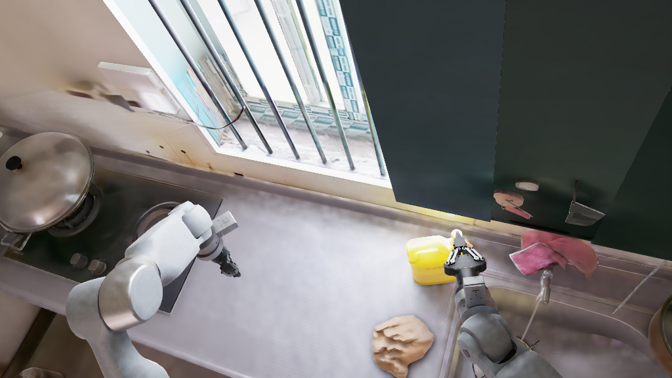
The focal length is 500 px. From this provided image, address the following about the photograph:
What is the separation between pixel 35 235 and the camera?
1776 mm

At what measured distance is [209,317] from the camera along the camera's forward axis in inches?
59.36

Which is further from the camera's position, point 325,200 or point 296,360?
point 325,200

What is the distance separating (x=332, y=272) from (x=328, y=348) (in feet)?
0.73

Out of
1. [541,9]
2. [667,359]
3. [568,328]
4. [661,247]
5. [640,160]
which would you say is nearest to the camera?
[541,9]

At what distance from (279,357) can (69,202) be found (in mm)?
834

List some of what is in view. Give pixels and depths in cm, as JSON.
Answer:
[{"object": "silver pot", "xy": [33, 233], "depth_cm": 159.0}, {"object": "pink cloth", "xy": [585, 260], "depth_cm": 120.3}, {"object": "dark cabinet door", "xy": [445, 82], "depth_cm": 65.7}]

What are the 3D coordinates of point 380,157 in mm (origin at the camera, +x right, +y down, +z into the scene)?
(118, -85, 1324)

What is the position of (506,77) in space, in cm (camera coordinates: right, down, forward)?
(21.1, -13.7, 61.3)

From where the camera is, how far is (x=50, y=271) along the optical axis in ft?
5.54

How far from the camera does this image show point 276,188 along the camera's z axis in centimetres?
162.4

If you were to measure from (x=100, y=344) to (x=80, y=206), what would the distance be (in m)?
1.16

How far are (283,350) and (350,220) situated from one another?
17.28 inches

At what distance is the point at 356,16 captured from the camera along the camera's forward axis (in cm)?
60.5

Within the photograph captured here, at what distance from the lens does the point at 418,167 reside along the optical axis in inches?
34.46

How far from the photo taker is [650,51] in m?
0.51

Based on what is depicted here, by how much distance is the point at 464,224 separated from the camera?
4.673ft

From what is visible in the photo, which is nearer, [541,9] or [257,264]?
[541,9]
